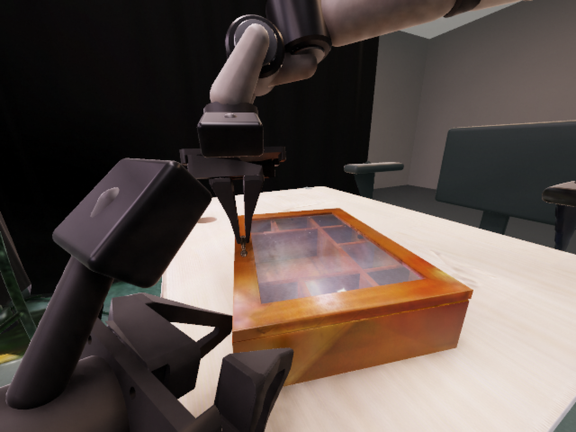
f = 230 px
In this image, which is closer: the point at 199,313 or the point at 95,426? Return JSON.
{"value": "point at 95,426"}

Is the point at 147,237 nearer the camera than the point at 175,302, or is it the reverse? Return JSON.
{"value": "point at 147,237"}

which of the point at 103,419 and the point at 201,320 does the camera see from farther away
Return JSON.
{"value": "point at 201,320"}

